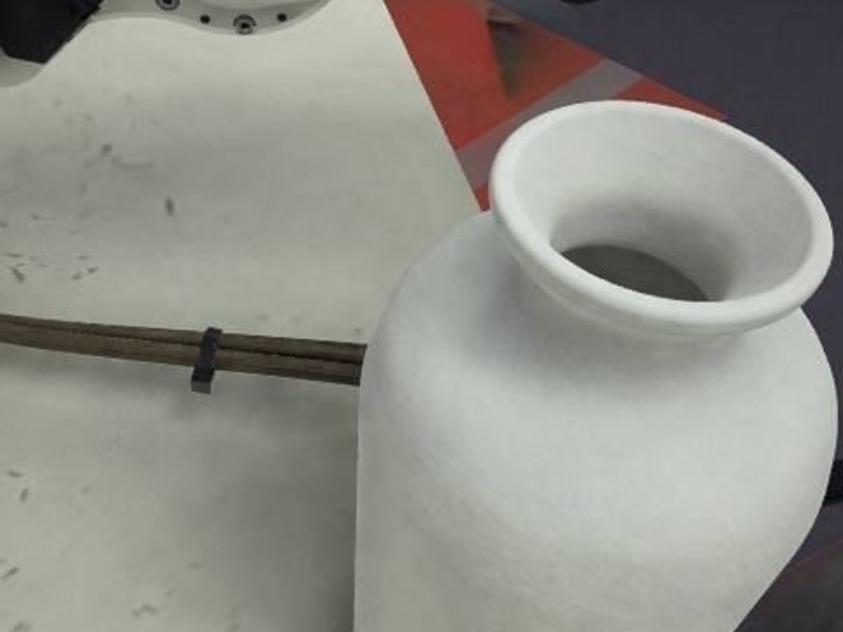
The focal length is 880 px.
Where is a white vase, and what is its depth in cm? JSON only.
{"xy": [561, 420], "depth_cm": 11.6}
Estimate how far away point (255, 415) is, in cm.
25.3
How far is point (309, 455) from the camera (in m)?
0.245
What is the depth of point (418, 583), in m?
0.136
